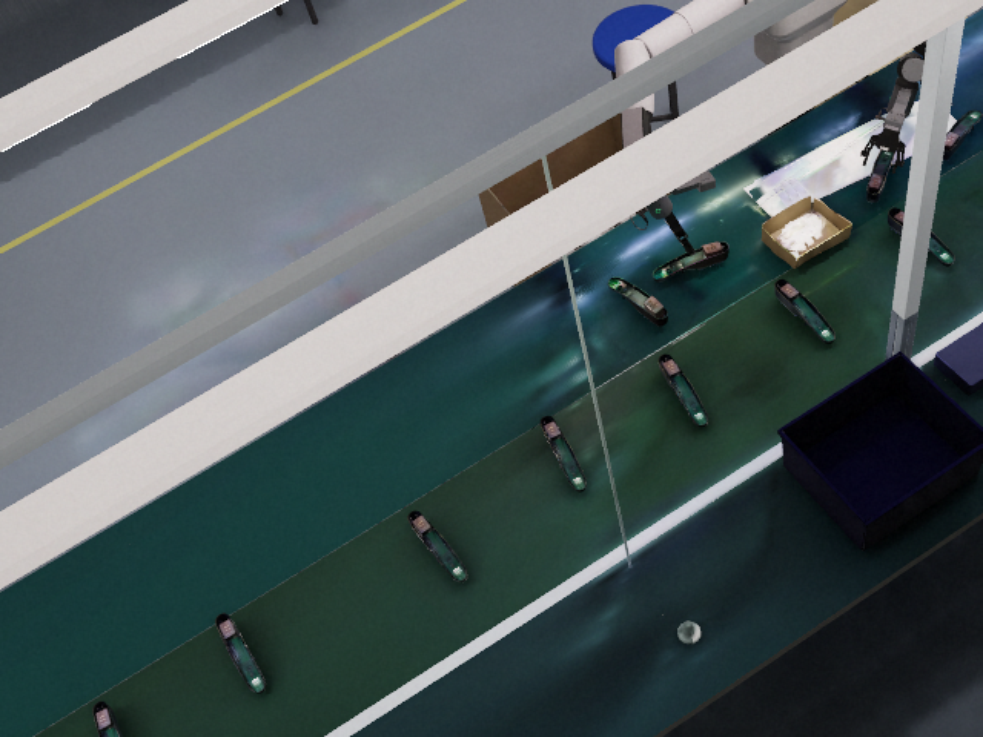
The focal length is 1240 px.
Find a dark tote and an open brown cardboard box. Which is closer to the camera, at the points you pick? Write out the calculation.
Dark tote: pixel (883, 479), depth ~ 278.3 cm
Open brown cardboard box: pixel (828, 240), depth ~ 313.0 cm
Depths: 278.3 < 313.0
Closer: dark tote
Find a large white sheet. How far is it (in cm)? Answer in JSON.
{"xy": [847, 138], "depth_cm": 336.9}
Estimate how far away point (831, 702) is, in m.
3.279
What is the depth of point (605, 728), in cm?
258.4
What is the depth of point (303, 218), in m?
4.640
